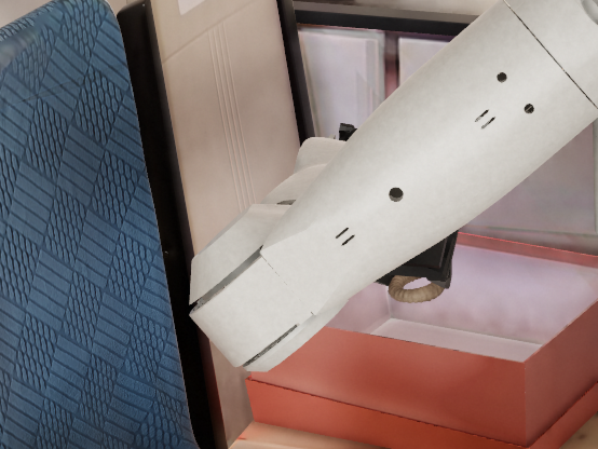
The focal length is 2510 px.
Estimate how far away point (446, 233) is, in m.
1.862
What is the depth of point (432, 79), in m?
1.837
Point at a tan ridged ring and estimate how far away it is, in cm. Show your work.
Location: (427, 294)
Endpoints: (388, 286), (441, 293)
Span in pixels = sqrt((441 - 388)^2 + (293 - 286)^2) = 53 px
Real span ≈ 5.3 cm
Distance from the camera = focal length * real span / span in pixels = 2510 * 5.3 / 53 = 251.0 cm
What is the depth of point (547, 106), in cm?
181.2
